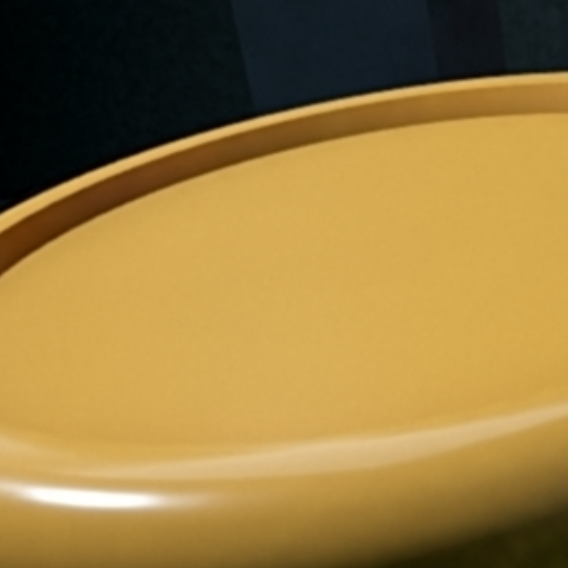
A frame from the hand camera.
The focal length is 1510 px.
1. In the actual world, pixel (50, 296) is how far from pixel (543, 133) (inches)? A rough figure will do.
1
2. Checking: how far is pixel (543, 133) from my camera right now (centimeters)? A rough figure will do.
8
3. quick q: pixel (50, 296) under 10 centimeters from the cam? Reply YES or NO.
YES
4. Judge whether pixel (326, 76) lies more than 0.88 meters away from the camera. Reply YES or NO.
NO
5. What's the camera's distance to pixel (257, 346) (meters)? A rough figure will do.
0.06
